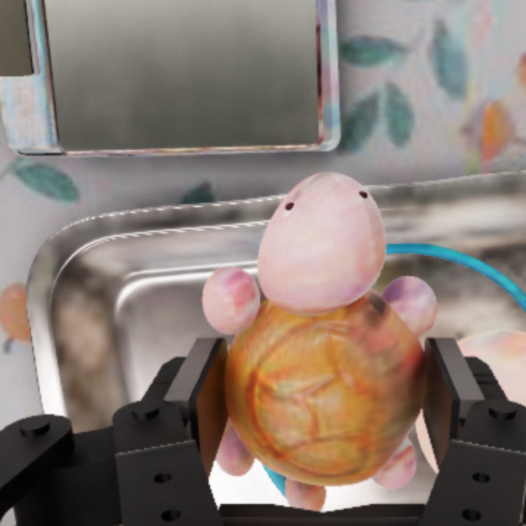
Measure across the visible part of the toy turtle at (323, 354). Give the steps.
Actual size ≈ 7.3 cm
Edges: (309, 176), (335, 486)
Size in the image = √((335 − 309)² + (486 − 176)²) = 311 px
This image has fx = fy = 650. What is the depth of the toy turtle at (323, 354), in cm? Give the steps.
Depth = focal length × actual size / size in the image = 650 × 7.3 / 311 = 15.3 cm
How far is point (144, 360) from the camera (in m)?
0.267
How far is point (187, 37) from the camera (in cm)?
22.7
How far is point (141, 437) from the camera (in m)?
0.112
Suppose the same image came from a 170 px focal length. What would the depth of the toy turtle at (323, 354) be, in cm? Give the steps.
Depth = focal length × actual size / size in the image = 170 × 7.3 / 311 = 4.0 cm
